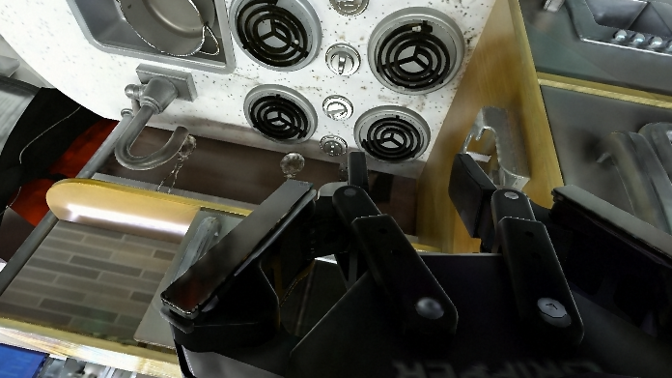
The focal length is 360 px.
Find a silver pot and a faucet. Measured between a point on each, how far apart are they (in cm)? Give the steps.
Silver pot: at (169, 14), depth ~ 61.0 cm
Faucet: at (156, 160), depth ~ 51.4 cm
Offset across the image ~ 25.2 cm
Depth offset = 61.0 - 51.4 = 9.6 cm
Straight-line distance = sqrt(offset across the image**2 + depth offset**2) = sqrt(25.2**2 + 9.6**2) = 27.0 cm
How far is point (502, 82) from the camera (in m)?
0.36
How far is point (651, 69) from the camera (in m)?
0.35
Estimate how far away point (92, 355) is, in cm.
41.7
